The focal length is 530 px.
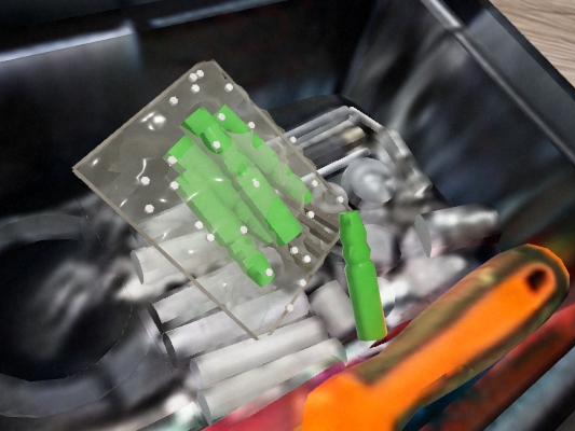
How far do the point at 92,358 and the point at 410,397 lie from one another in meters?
0.06

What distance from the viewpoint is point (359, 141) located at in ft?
0.49

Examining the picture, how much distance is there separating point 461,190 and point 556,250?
0.03 meters

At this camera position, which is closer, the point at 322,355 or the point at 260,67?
the point at 322,355

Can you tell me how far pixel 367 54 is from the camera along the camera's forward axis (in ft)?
0.49

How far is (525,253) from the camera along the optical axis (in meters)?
0.12

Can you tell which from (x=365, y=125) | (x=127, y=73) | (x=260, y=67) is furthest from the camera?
(x=365, y=125)

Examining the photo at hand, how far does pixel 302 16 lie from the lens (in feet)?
0.41

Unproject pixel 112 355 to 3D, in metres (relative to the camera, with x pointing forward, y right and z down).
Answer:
(0.105, -0.034, 0.027)

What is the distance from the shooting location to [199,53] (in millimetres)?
115

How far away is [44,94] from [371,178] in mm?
82

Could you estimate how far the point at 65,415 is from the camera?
10.0 cm

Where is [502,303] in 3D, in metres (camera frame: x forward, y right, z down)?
(0.110, 0.046, 0.019)

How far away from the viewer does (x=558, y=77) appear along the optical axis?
0.12m

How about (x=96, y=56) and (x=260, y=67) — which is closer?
(x=96, y=56)

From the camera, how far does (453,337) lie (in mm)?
105

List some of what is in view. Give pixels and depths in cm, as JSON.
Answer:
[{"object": "steel socket", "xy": [474, 224], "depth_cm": 13.1}, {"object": "thin metal rod", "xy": [334, 169], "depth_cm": 14.4}, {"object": "light grey cylinder", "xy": [213, 367], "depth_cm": 10.2}]
